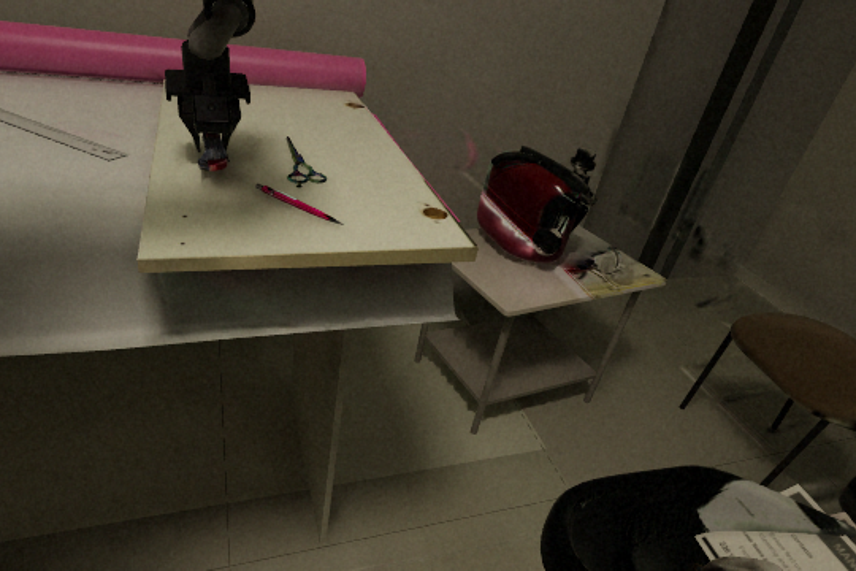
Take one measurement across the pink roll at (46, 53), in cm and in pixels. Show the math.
Real size ≈ 8.6 cm
Edge pixels: (45, 74), (49, 25)
Apparent size = √((49 − 45)² + (74 − 25)²) = 49 px
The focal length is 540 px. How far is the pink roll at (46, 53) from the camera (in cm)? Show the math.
Distance from the camera = focal length × real size / apparent size = 540 × 8.6 / 49 = 94.8 cm
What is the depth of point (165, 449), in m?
1.399
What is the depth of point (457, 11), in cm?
151.2
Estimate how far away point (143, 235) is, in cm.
59.5
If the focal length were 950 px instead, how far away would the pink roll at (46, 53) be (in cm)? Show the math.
Distance from the camera = focal length × real size / apparent size = 950 × 8.6 / 49 = 166.7 cm
